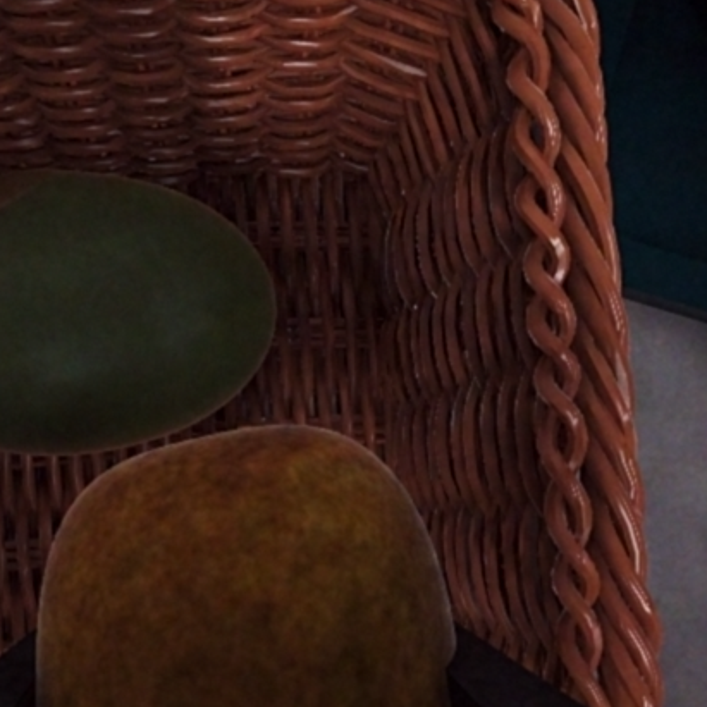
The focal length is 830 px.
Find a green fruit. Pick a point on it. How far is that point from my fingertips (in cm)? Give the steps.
Where the fingertips would meet: at (239, 650), depth ≈ 12.5 cm
Green fruit: at (47, 339), depth ≈ 14.4 cm
Forward = object depth - fingertip depth = 14.4 - 12.5 = 1.9 cm
Right of the fingertips ≈ -3.3 cm
Down from the fingertips ≈ -4.8 cm
Total distance = sqrt(forward^2 + right^2 + down^2) = sqrt(1.9^2 + (-3.3)^2 + (-4.8)^2) = 6.1 cm
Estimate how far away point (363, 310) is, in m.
0.204
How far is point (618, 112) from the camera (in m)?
0.204
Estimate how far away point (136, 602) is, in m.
0.093
